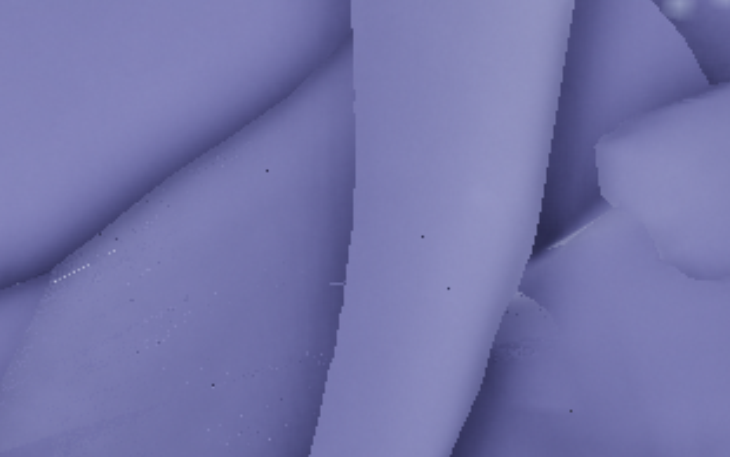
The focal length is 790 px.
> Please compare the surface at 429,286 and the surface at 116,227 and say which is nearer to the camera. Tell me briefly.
That's the surface at 429,286.
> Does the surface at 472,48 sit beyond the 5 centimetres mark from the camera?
no
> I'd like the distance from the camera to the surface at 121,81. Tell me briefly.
About 4.5 centimetres from the camera.
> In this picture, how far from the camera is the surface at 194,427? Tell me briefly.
I'd estimate 2.9 centimetres.
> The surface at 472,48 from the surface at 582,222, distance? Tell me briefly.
That's roughly 0.9 centimetres.
